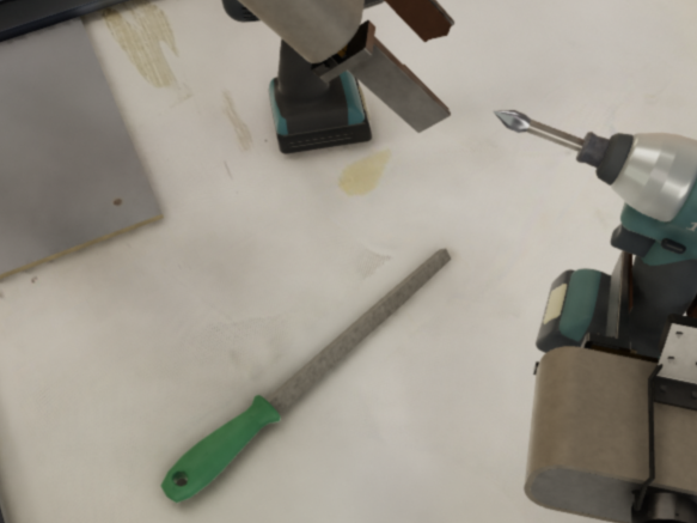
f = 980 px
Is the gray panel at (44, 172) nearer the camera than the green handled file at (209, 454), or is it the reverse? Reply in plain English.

It looks like the green handled file is nearer.

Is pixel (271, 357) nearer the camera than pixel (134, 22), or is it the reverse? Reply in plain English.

It looks like pixel (271, 357) is nearer.

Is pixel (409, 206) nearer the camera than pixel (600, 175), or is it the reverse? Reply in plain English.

It looks like pixel (600, 175) is nearer.

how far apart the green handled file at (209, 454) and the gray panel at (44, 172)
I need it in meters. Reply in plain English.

It comes to 0.324m.

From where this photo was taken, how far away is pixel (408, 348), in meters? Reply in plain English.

The camera is 0.806m from pixel (408, 348).

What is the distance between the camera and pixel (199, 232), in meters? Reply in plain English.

The depth is 0.871m.

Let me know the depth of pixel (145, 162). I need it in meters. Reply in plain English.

Somewhere near 0.912m.

